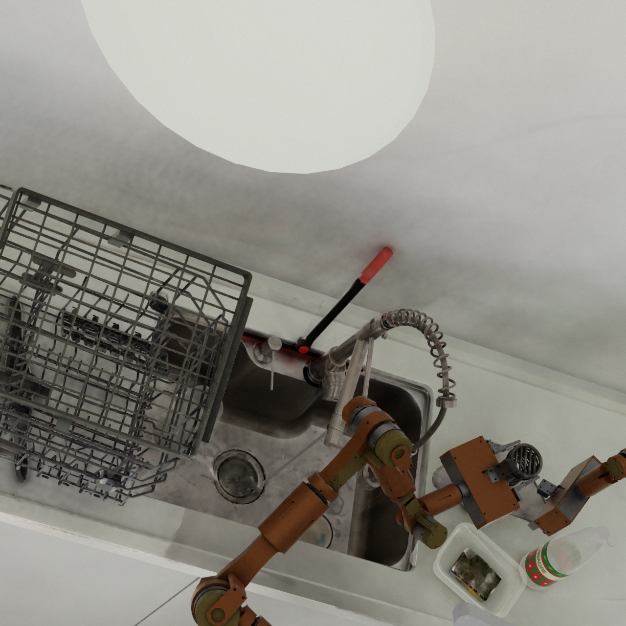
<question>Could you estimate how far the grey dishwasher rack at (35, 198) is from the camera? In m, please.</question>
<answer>4.11 m</answer>
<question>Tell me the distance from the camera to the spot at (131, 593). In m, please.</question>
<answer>4.78 m</answer>
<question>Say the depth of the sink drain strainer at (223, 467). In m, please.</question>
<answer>4.85 m</answer>
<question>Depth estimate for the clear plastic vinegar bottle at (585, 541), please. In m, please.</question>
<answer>4.57 m</answer>
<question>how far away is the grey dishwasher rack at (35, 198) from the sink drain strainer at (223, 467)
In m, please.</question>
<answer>0.95 m</answer>
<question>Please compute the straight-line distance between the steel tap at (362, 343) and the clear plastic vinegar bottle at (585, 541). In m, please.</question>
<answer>0.57 m</answer>
